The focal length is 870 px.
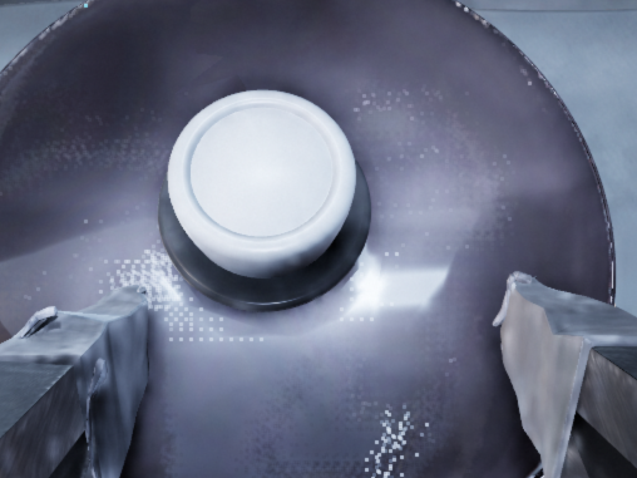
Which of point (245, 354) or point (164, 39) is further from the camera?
point (164, 39)

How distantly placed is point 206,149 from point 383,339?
1.50 inches

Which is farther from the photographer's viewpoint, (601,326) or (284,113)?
(284,113)

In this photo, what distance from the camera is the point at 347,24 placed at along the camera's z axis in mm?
149

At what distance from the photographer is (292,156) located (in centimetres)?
12.2

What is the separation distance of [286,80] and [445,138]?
0.092ft

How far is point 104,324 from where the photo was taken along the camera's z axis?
0.345 ft

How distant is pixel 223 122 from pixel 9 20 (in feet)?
0.87

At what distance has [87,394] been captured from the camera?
0.10m

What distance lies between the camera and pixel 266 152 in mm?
121

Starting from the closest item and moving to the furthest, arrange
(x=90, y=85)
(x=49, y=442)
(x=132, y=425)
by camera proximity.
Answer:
(x=49, y=442), (x=132, y=425), (x=90, y=85)

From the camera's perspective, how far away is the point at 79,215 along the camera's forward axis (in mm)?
135

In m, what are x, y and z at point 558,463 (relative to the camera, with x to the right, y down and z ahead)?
(0.030, 0.028, 0.107)

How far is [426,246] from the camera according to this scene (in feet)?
0.44

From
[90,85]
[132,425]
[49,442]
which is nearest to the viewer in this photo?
[49,442]

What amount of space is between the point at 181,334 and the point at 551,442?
54mm

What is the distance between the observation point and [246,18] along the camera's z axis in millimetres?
149

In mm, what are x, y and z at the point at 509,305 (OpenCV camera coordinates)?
(27, 9, 122)

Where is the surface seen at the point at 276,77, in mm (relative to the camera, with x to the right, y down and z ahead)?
(-7, -27, 145)

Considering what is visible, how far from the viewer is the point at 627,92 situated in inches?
13.81

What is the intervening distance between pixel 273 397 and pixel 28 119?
6.2 centimetres

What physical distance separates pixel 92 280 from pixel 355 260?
4.0 cm
